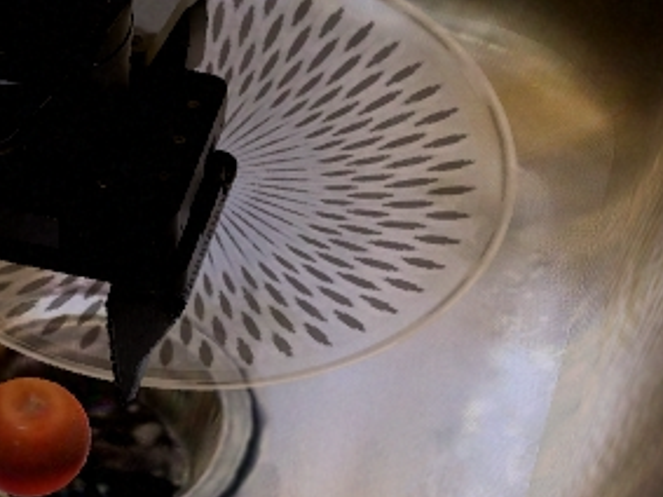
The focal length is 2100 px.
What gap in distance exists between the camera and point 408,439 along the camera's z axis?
703 mm

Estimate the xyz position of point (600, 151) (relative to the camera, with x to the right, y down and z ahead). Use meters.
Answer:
(0.103, -0.037, 0.809)

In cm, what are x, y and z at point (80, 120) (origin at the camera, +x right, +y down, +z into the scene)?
(-6.6, -3.4, 55.1)

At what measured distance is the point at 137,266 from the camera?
22.09 inches

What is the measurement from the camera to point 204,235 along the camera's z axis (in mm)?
581

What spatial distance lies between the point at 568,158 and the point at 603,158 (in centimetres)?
1.4

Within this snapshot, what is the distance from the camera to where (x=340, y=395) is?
2.354 ft

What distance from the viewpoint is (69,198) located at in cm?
55.4

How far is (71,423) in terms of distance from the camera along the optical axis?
663 millimetres

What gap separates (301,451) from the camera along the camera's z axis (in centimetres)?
69.8

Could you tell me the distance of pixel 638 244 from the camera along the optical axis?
71.8 centimetres

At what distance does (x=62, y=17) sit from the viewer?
52.5 centimetres

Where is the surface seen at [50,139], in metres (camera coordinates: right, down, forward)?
(-0.074, -0.029, 0.550)
